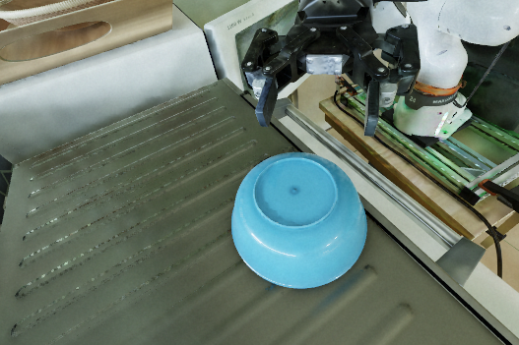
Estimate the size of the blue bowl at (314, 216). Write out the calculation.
Actual size ≈ 10.4 cm
Opposite edges: (299, 152), (299, 287)
Size in the image = 287 - 152 = 135 px
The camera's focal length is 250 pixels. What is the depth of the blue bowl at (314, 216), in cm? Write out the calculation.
Distance from the camera = focal length × actual size / size in the image = 250 × 10.4 / 135 = 19.3 cm
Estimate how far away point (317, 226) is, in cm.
17.3
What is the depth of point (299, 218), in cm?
17.8
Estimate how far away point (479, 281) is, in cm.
38.3
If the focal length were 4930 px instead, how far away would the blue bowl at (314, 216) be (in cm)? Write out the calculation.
Distance from the camera = focal length × actual size / size in the image = 4930 × 10.4 / 135 = 379.8 cm
